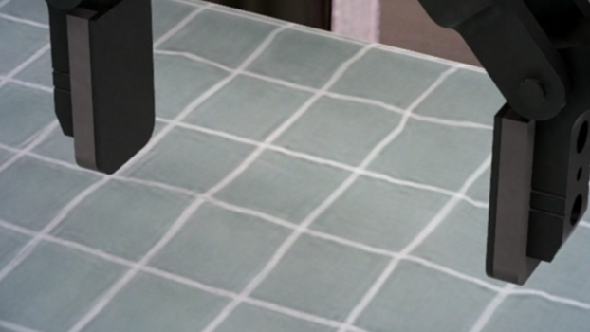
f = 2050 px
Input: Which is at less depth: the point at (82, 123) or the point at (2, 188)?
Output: the point at (82, 123)
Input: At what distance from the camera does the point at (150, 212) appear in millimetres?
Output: around 726 mm
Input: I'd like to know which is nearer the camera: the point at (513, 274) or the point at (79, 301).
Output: the point at (513, 274)
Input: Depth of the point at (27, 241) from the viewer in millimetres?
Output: around 710 mm
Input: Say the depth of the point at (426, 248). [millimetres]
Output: around 709 mm
